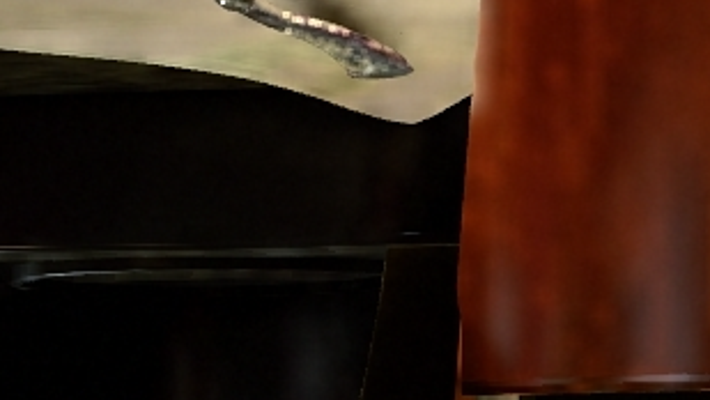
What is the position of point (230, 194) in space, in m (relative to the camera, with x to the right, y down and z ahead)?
(-0.034, -0.001, 0.487)

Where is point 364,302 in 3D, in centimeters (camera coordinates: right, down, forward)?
(0.3, 3.6, 62.4)

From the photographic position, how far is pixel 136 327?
0.633 meters

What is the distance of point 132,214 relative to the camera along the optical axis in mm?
490

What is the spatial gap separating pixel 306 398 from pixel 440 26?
25.5 centimetres

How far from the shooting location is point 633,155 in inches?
4.81

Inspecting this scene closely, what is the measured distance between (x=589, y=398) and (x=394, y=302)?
546 mm

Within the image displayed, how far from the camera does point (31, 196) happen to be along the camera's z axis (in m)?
0.495

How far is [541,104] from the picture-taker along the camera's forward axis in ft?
0.430

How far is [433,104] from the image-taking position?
465 mm

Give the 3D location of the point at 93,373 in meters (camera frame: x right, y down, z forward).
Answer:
(-0.091, 0.061, 0.625)

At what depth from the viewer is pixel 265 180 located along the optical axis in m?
0.486

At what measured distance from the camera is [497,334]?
0.133 metres

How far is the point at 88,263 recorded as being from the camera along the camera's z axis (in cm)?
50.9
